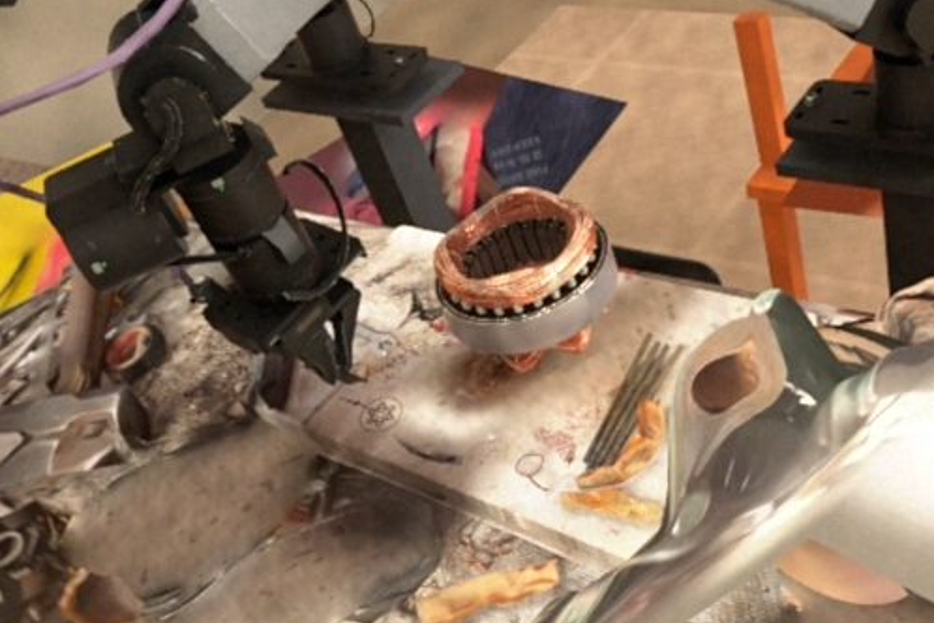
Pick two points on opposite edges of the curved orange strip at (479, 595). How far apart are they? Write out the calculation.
Real size: about 9.2 cm
Endpoints: (418, 616), (556, 569)
Size in pixels = sqrt((556 - 418)^2 + (616 - 569)^2) = 146 px
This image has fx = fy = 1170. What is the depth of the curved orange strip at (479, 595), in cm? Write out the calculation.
Depth = focal length * real size / size in pixels = 1170 * 9.2 / 146 = 73.7 cm
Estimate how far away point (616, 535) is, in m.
0.723
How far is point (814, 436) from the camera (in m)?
0.488
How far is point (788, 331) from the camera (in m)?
0.536
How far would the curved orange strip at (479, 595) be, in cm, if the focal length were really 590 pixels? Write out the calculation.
Depth = focal length * real size / size in pixels = 590 * 9.2 / 146 = 37.2 cm
